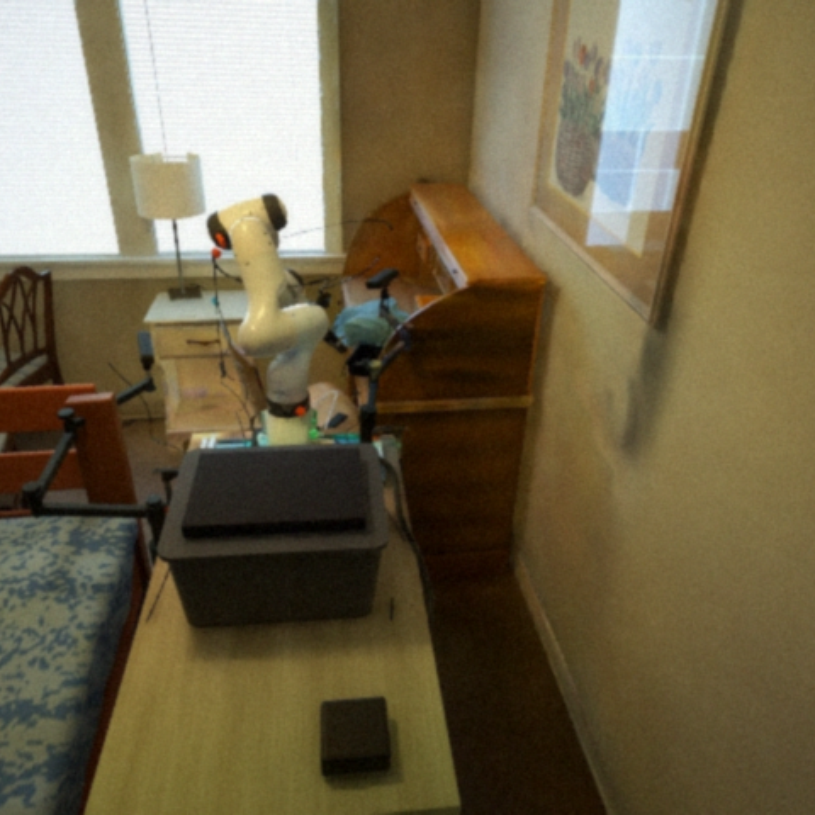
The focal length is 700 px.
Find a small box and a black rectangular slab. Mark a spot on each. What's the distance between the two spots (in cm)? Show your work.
Small box: at (350, 720), depth ~ 123.3 cm
Black rectangular slab: at (274, 479), depth ~ 150.3 cm
Offset across the image ~ 43.8 cm
Depth offset = 150.3 - 123.3 = 27.0 cm
Total distance = sqrt(offset across the image**2 + depth offset**2) = sqrt(43.8**2 + 27.0**2) = 51.5 cm
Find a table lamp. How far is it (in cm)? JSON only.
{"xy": [158, 194], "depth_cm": 288.4}
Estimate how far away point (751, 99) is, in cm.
120.8
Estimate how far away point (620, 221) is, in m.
1.677
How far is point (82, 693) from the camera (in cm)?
152.7
